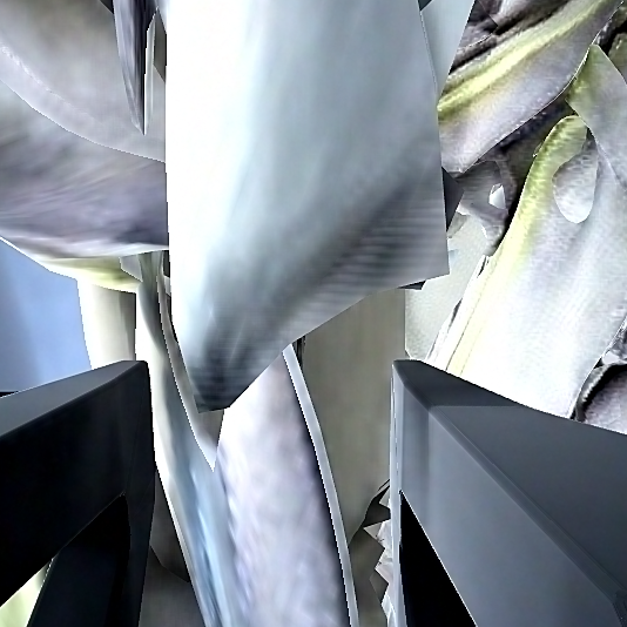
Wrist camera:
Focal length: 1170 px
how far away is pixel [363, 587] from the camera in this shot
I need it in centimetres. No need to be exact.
21
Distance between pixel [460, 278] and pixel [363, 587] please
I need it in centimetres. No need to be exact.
52
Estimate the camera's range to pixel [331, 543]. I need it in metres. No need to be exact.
0.14
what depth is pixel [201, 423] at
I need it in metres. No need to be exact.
0.15
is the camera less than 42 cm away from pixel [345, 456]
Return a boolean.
True
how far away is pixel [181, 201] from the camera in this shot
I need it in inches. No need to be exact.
3
